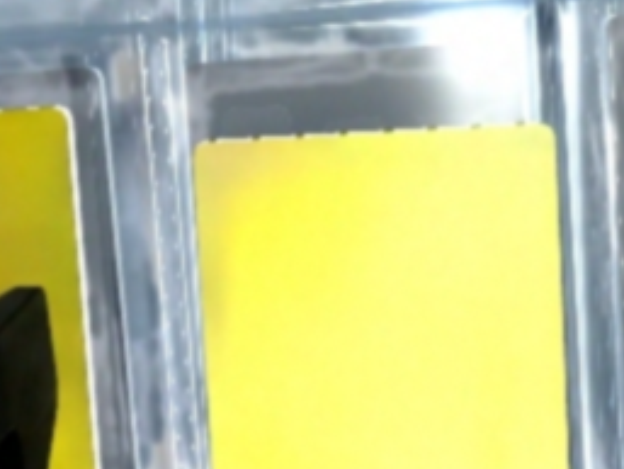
* **dist point (x=239, y=419) to point (x=244, y=270) (inches):** 1
* **dist point (x=217, y=273) to point (x=481, y=455) (inches):** 2
* **viewer distance to point (x=481, y=455) (inches):** 7
* **depth to point (x=268, y=467) (inches):** 7
* **point (x=358, y=424) range from camera (inches):** 7
* **point (x=217, y=273) depth from viewpoint (inches):** 7
